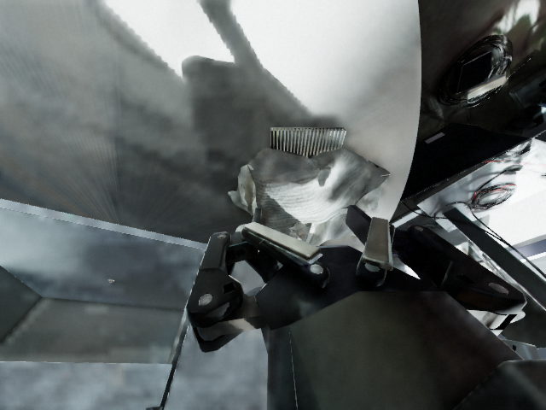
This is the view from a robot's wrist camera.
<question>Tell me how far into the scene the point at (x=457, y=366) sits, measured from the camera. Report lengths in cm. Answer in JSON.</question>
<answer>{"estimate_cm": 2.9}</answer>
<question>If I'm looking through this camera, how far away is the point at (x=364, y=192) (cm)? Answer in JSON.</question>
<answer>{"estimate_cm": 20.6}</answer>
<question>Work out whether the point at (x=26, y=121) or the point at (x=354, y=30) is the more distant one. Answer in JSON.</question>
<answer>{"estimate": "point at (x=26, y=121)"}</answer>
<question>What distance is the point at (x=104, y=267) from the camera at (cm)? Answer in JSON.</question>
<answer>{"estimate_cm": 22.5}</answer>
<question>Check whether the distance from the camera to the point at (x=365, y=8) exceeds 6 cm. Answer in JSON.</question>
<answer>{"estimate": true}</answer>
